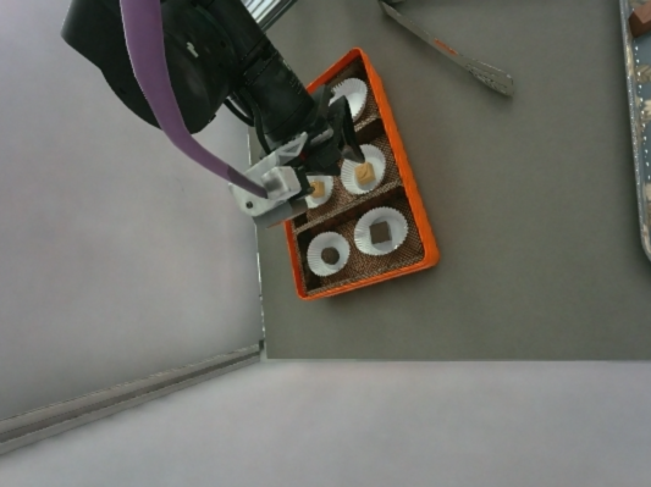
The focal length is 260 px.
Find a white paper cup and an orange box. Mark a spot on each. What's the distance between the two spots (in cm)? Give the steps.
White paper cup: pixel (362, 236), depth: about 37.4 cm
Orange box: pixel (435, 253), depth: about 31.3 cm
Difference in the image plane: about 8.9 cm
Depth difference = 37.4 - 31.3 = 6.1 cm
Total distance = sqrt(difference in the image plane^2 + depth difference^2) = sqrt(8.9^2 + 6.1^2) = 10.8 cm
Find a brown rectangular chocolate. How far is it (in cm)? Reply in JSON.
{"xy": [644, 23], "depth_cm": 23.3}
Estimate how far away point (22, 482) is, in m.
0.195
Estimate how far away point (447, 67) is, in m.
0.348
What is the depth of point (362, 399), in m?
0.249
